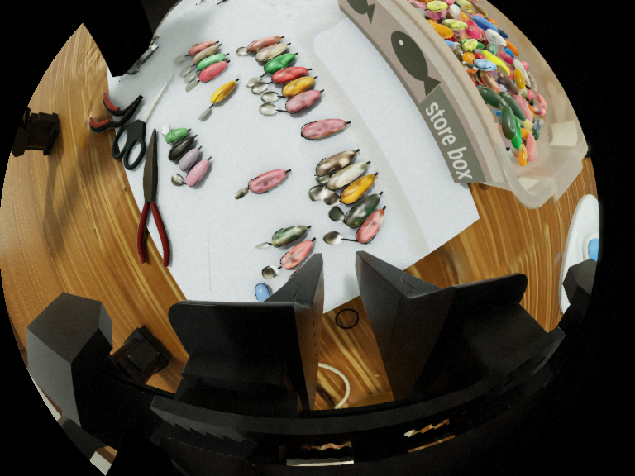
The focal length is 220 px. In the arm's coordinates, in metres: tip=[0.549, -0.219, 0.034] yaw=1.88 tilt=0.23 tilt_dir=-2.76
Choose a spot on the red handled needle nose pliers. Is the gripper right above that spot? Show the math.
Red handled needle nose pliers: at (152, 160)
Going straight down, the gripper lands at: (330, 236)
Error right in the picture ≈ -0.177 m
Error up in the picture ≈ 0.089 m
Picture right, in the arm's axes = (cos(yaw), sin(yaw)) = (cos(1.88), sin(1.88)) = (-0.304, 0.953)
Picture up, in the arm's axes = (-sin(yaw), cos(yaw)) = (-0.953, -0.304)
Move = error right × picture right + error up × picture up = -0.177 × (-0.304, 0.953) + 0.089 × (-0.953, -0.304) = (-0.031, -0.196) m
Goal = tip + move = (0.549, -0.219) + (-0.031, -0.196) = (0.518, -0.415) m
Length of the move = √((-0.031)² + (-0.196)²) = 0.198 m
Lined up (within 0.02 m)? 0.198 ≥ 0.02, so no
